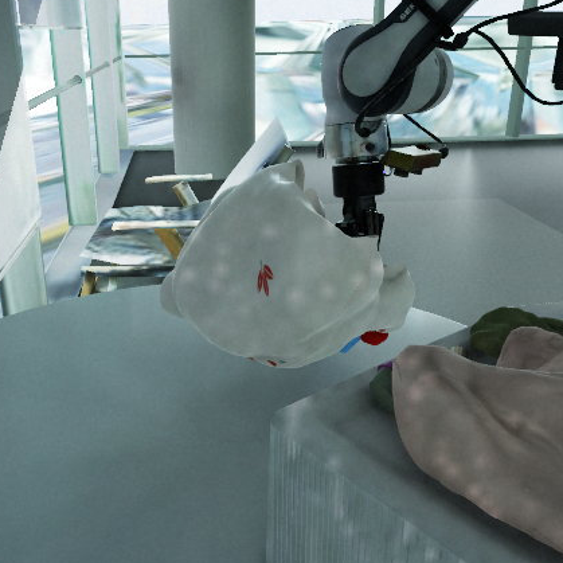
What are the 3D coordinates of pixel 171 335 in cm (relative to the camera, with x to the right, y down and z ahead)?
(-17.7, 8.5, 100.1)

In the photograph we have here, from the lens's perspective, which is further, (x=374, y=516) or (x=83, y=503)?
(x=83, y=503)

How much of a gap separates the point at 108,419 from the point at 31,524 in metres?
0.18

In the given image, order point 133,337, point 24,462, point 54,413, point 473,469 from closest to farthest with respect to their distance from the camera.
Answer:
point 473,469 < point 24,462 < point 54,413 < point 133,337

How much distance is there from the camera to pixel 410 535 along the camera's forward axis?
1.399ft

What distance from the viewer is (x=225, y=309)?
2.479ft

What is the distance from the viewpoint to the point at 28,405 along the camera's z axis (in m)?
0.81

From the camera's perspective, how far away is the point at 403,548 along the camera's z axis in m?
0.43

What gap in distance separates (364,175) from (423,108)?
0.12 metres

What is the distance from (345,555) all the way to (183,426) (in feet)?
1.11

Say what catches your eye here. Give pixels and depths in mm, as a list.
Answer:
- white bag (264,264): 715 mm

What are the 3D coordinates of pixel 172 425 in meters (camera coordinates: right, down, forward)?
(-0.136, 0.176, 0.779)

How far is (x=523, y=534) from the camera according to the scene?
1.396ft

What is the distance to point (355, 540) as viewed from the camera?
0.47m

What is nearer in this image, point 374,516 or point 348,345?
point 374,516

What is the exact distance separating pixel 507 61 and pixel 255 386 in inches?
20.30

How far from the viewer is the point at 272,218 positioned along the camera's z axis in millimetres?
719

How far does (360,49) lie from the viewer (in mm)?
766
